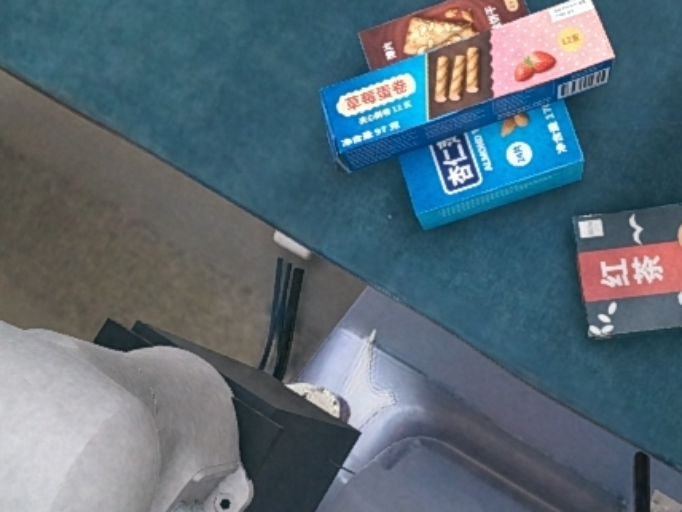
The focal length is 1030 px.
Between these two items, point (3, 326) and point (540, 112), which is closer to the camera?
point (3, 326)

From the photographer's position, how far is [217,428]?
30.32 inches

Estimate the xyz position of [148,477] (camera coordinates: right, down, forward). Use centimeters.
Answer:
(-8.6, 10.0, 46.7)

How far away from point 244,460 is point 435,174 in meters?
0.264

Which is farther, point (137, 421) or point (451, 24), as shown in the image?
point (451, 24)

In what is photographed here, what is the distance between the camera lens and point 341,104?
0.751 m

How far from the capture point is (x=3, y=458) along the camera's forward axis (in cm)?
43.0

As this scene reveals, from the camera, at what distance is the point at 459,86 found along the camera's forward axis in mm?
737

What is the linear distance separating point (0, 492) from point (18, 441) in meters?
0.021

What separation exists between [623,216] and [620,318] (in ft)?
0.259

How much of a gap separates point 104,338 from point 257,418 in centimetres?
14.4

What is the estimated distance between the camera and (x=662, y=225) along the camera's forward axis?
77.2 cm

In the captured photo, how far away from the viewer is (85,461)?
43.6cm

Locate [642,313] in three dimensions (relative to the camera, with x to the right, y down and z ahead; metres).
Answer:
(0.226, 0.043, 0.761)

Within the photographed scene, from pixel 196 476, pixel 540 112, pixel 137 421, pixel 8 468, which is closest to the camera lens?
pixel 8 468

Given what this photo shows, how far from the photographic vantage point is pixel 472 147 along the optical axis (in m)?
0.775

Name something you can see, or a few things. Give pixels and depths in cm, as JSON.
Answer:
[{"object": "cookie box", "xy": [548, 149], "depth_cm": 76.5}]

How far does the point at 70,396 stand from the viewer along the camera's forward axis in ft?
1.481
